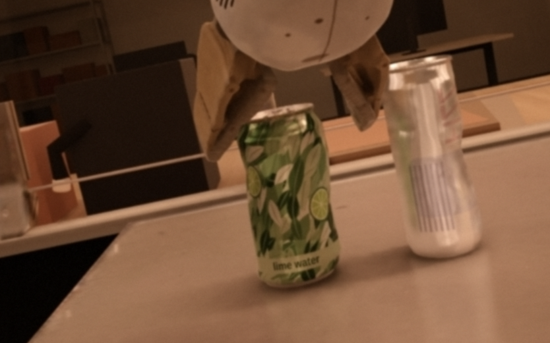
Please tell me the depth of the silver drink can at pixel (x=453, y=230) as seen from the camera. (in centimetres) Answer in a sentence.
Answer:
That's 47.4 centimetres.
Please tell me the depth of pixel (x=347, y=93) as seen from the camera. (in centimetres) Tell me briefly.
Answer:
Depth: 41.0 centimetres.
Find the depth of the green drink can at pixel (x=286, y=164). (in centimetres) Answer in a sentence.
Answer:
It's 46.0 centimetres away.
